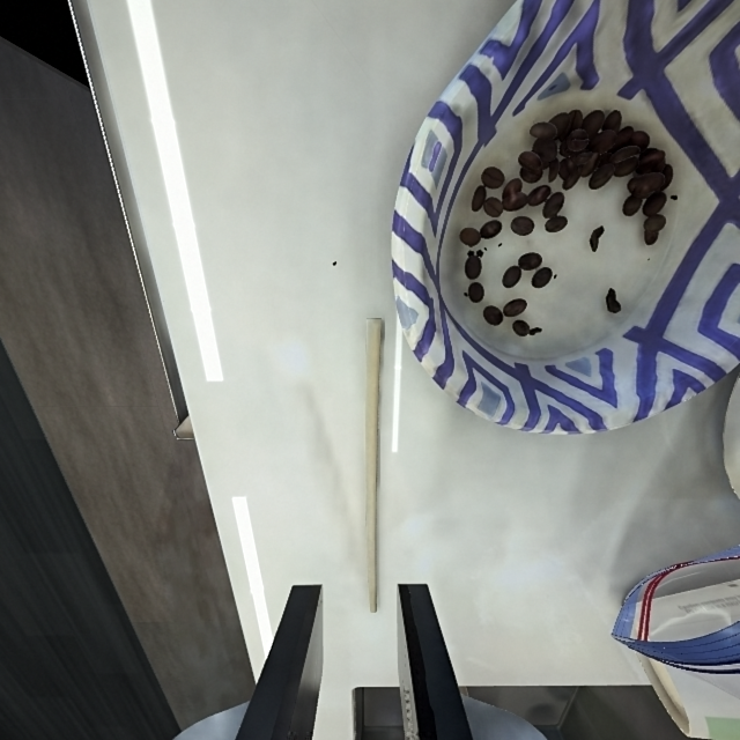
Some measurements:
Query: I wonder if the surface at (258,533) is further away from the camera than the surface at (436,424). Yes or no?
Result: yes
Query: Looking at this photo, would you say the surface at (648,712) is nearer to the camera than the wooden chopstick at pixel (375,343)? Yes or no?
Result: no
Query: How far from the wooden chopstick at pixel (375,343) is the surface at (258,533)? Tell me briefly.
Result: Straight line: 152 mm.
Query: Could you check if the surface at (119,389) is closer to the camera than 500 mm? Yes or no?
Result: no
Query: What is the distance between the surface at (119,389) and the surface at (223,427), measured point to point? Tell me briefly.
Result: Looks like 1251 mm.
Query: I need the actual distance from the surface at (436,424) to the surface at (370,376), not the on-screen one. Answer in a sentence.
Result: That's roughly 49 mm.
Query: Checking: how far is the surface at (223,427) from my camera right now? Tell me briefly.
Result: Roughly 169 mm.
